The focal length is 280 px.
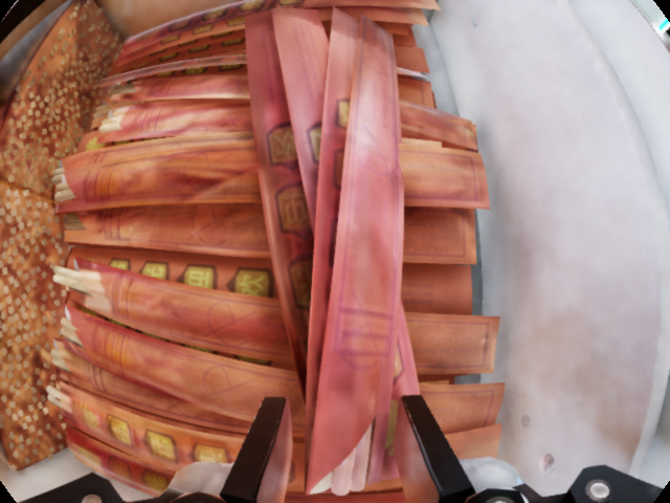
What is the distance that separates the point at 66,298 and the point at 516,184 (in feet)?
0.846

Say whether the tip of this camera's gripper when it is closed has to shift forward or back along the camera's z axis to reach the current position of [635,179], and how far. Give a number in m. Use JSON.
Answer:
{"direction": "back", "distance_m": 0.029}

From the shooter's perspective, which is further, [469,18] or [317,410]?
[469,18]

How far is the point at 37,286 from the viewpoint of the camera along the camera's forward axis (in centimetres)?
9.8

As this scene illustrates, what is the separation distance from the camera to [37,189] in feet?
0.315

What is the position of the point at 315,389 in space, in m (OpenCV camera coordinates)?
(-0.005, 0.036, 0.067)

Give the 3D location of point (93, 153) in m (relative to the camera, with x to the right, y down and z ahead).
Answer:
(-0.137, -0.055, 0.110)

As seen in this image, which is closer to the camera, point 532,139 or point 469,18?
point 532,139

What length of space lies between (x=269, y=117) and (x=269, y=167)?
2.2cm

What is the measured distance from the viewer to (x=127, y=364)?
0.093 meters

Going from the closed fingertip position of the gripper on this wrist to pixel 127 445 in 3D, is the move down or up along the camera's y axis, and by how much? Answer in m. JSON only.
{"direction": "down", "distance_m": 0.043}

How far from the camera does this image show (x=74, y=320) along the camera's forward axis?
97 millimetres

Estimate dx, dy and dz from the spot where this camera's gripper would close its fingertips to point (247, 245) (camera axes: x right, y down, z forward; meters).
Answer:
(-0.039, -0.052, 0.041)

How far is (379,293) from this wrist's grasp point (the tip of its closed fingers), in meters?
0.040

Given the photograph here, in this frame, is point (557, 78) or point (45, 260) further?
point (45, 260)

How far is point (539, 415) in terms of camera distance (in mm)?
74

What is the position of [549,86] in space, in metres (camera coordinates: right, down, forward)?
(0.078, -0.060, 0.068)

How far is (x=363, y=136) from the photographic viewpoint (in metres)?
0.092

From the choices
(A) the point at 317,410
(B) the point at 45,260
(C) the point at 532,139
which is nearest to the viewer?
(A) the point at 317,410

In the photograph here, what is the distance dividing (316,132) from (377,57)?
6.2cm

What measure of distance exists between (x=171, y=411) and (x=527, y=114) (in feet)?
0.662

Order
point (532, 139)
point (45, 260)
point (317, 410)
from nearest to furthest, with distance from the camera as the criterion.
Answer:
1. point (317, 410)
2. point (532, 139)
3. point (45, 260)

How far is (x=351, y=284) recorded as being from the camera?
74mm

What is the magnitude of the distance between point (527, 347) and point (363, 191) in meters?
0.091

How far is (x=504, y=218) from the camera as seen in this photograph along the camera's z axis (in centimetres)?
11.3

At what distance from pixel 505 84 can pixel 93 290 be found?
8.80 inches

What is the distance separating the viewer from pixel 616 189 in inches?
1.90
